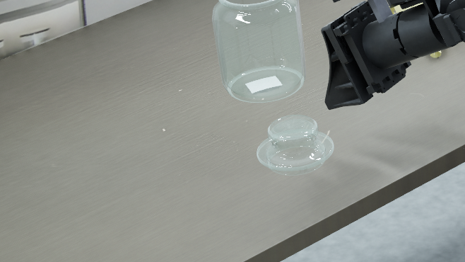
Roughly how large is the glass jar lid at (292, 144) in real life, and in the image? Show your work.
Physical span ≈ 8.0 cm
Edges: (267, 128), (322, 164)
Apparent span = √((322 - 267)² + (164 - 128)²) = 66 px
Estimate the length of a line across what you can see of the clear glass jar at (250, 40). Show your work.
Physical span ≈ 11.5 cm
Edges: (216, 45), (302, 35)
Apparent span = √((302 - 216)² + (45 - 35)²) = 87 px
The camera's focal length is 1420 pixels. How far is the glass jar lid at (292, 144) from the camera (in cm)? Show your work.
Distance = focal length · physical span / apparent span = 1420 · 8.0 / 66 = 172.1 cm
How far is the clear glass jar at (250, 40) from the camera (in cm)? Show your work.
Distance = focal length · physical span / apparent span = 1420 · 11.5 / 87 = 187.7 cm
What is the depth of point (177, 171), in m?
1.759
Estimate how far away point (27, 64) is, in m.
2.079
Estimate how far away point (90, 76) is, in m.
2.024
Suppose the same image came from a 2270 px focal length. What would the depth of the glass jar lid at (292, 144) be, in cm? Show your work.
Distance = focal length · physical span / apparent span = 2270 · 8.0 / 66 = 275.2 cm
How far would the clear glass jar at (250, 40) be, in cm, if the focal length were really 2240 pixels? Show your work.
Distance = focal length · physical span / apparent span = 2240 · 11.5 / 87 = 296.1 cm
